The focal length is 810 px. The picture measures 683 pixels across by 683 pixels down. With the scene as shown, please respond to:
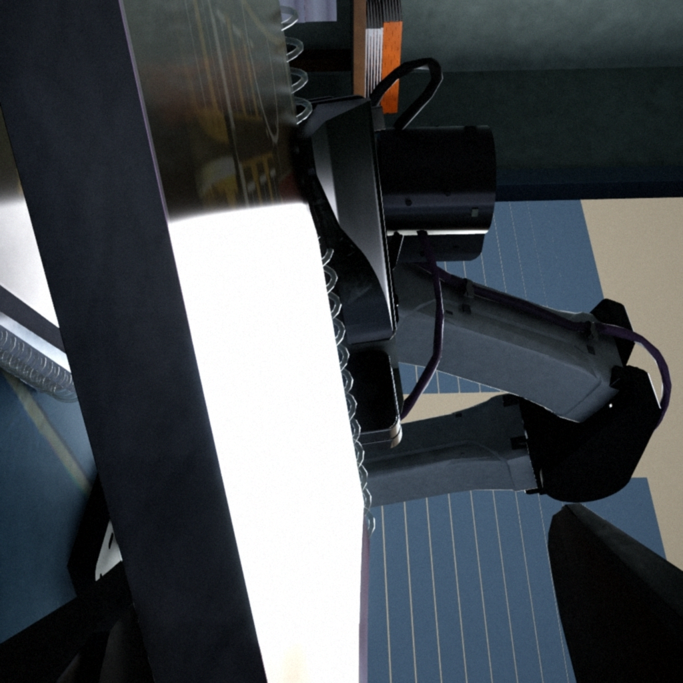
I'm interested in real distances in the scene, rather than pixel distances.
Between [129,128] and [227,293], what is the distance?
4.0 cm

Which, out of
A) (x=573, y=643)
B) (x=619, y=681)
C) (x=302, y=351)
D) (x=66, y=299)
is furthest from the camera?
(x=302, y=351)

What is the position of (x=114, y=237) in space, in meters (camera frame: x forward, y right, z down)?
(0.084, -0.023, -0.011)

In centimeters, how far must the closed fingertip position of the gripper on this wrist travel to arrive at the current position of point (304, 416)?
6.0

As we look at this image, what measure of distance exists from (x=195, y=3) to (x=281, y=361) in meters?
0.07

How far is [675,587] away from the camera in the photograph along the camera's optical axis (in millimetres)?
101

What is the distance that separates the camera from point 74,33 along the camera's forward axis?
7.9 centimetres

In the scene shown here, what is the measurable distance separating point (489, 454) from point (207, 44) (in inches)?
19.51

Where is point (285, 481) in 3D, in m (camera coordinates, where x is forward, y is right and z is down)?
(0.149, -0.010, 0.026)

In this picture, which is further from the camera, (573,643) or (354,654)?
(354,654)

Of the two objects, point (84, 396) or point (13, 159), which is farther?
point (13, 159)

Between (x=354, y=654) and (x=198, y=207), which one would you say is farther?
(x=354, y=654)

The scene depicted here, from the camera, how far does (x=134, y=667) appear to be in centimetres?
10.0

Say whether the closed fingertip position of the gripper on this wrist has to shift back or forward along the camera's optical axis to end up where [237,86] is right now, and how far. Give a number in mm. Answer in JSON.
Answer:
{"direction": "forward", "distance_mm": 26}

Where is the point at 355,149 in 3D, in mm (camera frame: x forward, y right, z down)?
(300, 5, -71)

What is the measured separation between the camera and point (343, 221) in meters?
0.29

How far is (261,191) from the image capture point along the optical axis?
0.18 m

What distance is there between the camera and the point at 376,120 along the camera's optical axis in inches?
13.05

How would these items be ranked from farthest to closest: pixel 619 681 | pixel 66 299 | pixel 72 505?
pixel 72 505 → pixel 619 681 → pixel 66 299

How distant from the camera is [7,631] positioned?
488 millimetres

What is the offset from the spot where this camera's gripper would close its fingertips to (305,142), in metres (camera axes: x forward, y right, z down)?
(0.110, -0.017, -0.089)

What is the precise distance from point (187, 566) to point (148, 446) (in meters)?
0.01

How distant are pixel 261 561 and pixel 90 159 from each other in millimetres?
56

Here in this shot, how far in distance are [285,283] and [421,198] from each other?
0.23 m

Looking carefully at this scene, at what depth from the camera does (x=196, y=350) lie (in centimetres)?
8.7

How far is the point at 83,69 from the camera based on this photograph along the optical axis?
0.08 meters

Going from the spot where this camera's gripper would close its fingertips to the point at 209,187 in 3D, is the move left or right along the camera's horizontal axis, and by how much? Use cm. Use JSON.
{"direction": "left", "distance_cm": 2.4}
